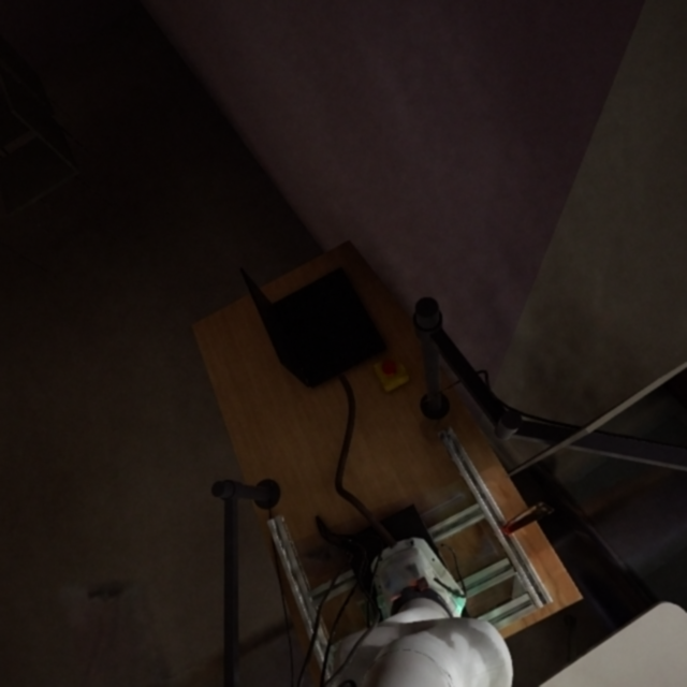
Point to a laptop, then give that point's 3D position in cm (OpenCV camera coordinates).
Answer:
[330,350], at (-3.8, 2.0, 122.4)

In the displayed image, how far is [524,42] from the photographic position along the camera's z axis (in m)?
0.299

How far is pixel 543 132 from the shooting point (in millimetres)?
333

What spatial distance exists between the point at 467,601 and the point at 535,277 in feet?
2.674

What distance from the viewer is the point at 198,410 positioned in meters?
2.083

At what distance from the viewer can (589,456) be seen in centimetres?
121.9

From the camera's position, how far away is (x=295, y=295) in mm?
1311

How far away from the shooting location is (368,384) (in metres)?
1.188

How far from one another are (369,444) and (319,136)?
751 mm

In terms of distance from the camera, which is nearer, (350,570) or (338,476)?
(350,570)

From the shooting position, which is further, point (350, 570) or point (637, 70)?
point (350, 570)

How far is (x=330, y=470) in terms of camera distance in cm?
112.9

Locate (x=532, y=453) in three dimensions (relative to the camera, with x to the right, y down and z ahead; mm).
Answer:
(399, 232, 911)

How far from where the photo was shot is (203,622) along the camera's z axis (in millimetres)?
1739

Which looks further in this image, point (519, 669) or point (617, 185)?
point (519, 669)

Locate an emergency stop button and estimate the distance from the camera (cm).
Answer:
(392, 369), 110.4 cm

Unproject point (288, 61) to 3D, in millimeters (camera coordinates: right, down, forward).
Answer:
(-106, -538, 825)

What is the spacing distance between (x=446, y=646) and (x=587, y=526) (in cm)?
84.3

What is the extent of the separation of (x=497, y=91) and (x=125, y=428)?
223.7 cm
